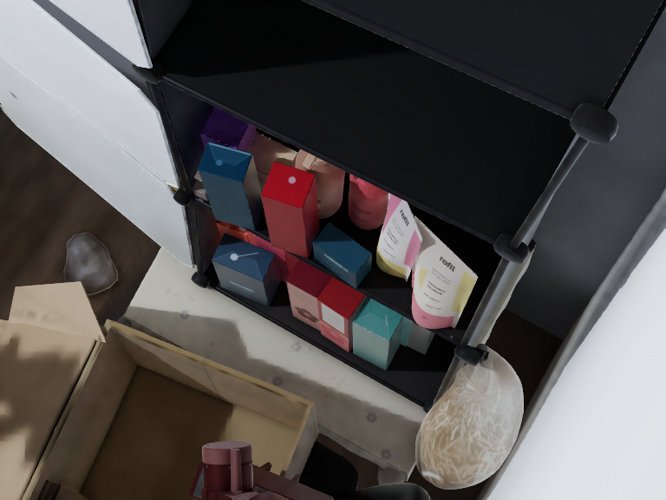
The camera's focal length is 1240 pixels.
Of the dark blue package at pixel (259, 273) and point (444, 97), the shallower in depth is point (444, 97).
Ranking point (492, 426) and point (374, 177) by depth, the farther comes out as point (492, 426).
The blue box at pixel (237, 182) has a depth from the camera of 1.47m.
The distance between the lens and point (51, 94) is 1.69m.
Along the camera's viewing axis, point (35, 90) is 1.74m out.
The distance between the lens and the red box at pixel (291, 211) is 1.46m.
